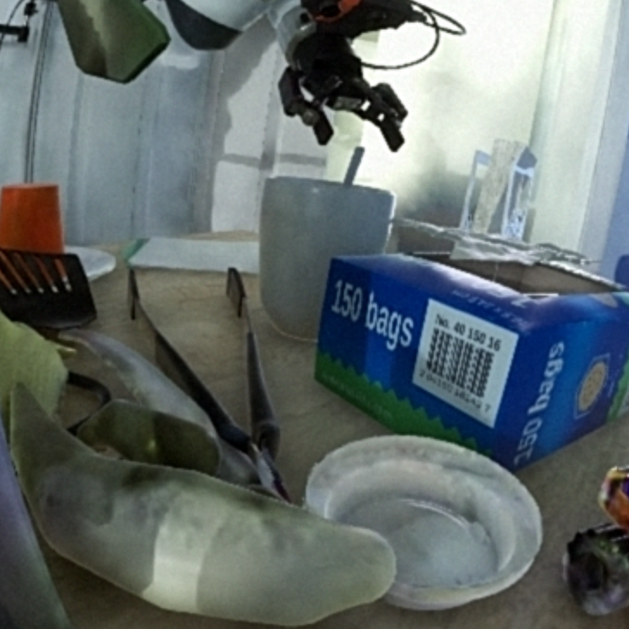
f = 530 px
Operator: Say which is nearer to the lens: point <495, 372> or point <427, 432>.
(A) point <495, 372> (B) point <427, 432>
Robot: A
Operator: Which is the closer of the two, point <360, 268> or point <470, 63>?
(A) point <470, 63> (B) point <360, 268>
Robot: B
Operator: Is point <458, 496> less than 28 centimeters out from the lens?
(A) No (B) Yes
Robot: B
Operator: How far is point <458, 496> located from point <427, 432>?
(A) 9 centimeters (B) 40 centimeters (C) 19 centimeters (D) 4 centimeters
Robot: D
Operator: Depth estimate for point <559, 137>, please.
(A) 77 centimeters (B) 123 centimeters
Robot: A
